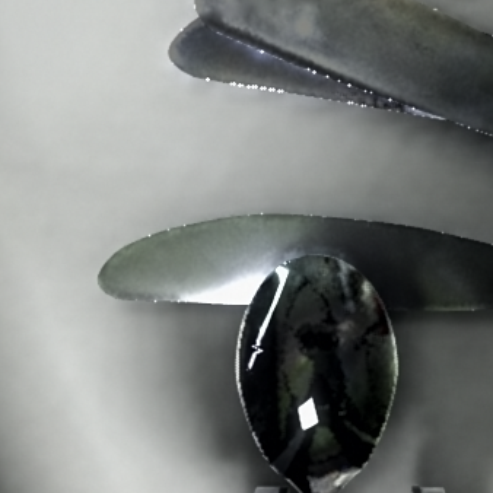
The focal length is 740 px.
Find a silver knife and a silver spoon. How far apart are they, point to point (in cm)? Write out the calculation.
Silver knife: pixel (423, 267), depth ≈ 14.9 cm
Silver spoon: pixel (293, 377), depth ≈ 14.1 cm
Gap across the image ≈ 3.3 cm
Depth gap = 14.9 − 14.1 = 0.8 cm
Straight-line distance = √(gap across the image² + depth gap²) = √(3.3² + 0.8²) = 3.4 cm
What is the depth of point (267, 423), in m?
0.144
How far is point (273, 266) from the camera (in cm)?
14.9
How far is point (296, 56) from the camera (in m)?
0.141
